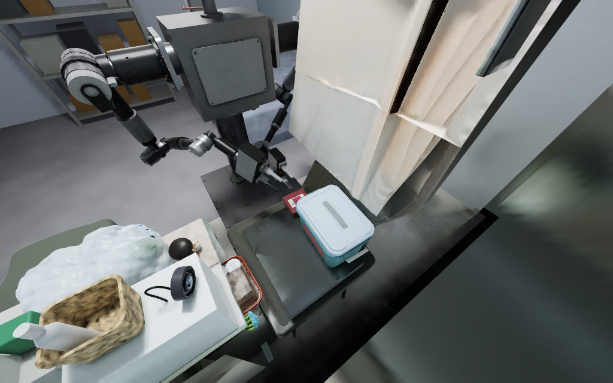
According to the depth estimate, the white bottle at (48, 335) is 0.289 meters from the camera.
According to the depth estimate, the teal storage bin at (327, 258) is 0.795 meters from the camera.
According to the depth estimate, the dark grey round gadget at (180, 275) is 0.388 meters from the camera.
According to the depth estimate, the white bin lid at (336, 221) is 0.788 meters from the camera.
